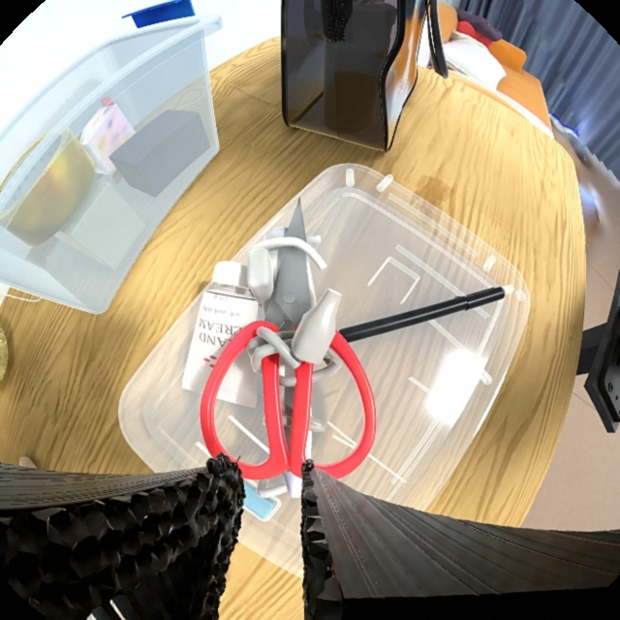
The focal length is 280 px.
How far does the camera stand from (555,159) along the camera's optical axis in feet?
0.87

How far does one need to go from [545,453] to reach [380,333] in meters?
0.19

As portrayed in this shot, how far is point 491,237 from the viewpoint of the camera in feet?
0.71

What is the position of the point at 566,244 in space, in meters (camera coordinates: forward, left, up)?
(0.218, -0.291, 0.074)

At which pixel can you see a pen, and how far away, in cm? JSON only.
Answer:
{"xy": [424, 315], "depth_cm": 17.6}

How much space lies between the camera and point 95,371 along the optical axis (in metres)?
0.18

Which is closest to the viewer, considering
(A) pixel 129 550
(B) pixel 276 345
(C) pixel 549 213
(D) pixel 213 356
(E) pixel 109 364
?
(A) pixel 129 550

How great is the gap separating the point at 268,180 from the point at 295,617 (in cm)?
37.0

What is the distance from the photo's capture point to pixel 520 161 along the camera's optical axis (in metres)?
0.25

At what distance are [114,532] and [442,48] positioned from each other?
441mm

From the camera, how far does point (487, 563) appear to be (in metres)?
0.01

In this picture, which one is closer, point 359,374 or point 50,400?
point 359,374

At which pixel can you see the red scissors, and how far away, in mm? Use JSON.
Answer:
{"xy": [287, 290], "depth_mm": 155}

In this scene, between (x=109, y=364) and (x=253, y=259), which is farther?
(x=109, y=364)

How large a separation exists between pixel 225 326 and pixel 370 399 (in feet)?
0.29

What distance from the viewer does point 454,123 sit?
0.879 feet

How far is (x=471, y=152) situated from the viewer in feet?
0.82

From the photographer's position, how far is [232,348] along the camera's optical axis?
143mm

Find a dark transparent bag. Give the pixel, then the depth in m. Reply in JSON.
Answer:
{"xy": [356, 89], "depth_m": 0.162}

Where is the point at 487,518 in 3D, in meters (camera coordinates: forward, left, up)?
(0.145, -0.139, -0.163)
